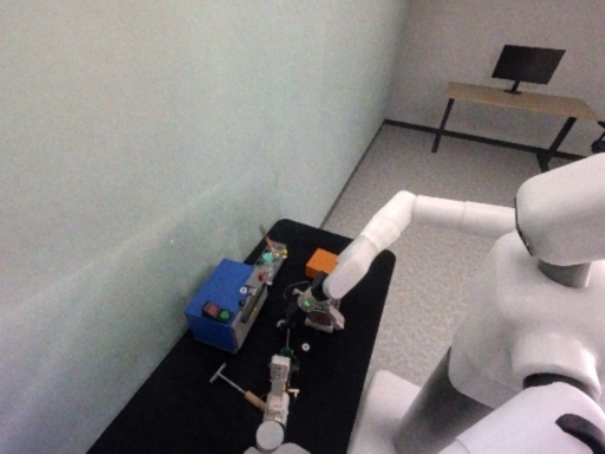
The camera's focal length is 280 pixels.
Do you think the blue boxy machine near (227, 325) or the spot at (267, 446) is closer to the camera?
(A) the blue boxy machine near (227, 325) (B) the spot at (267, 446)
B
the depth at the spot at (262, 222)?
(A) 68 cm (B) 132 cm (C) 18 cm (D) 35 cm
B
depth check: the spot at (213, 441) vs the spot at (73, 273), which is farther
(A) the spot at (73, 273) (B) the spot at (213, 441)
B
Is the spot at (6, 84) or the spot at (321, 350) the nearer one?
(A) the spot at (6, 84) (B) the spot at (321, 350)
A
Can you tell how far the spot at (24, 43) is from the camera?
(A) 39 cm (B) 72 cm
A
